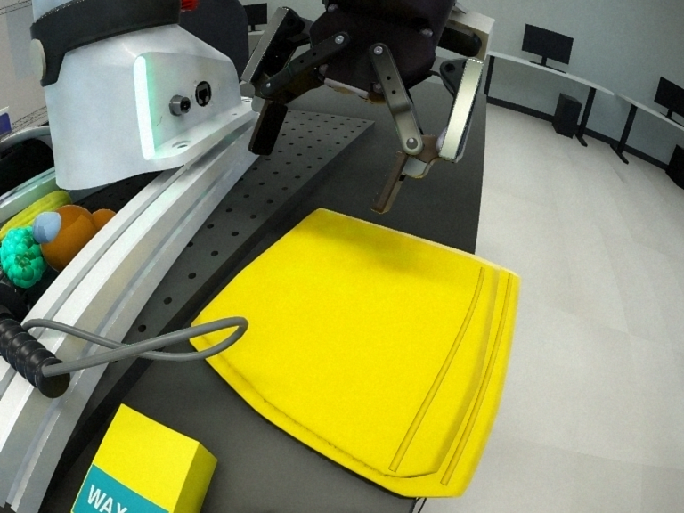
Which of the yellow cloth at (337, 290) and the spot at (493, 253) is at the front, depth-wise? The yellow cloth at (337, 290)
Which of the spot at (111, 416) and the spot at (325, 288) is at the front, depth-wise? The spot at (111, 416)
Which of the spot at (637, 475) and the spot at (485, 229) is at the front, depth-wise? The spot at (637, 475)
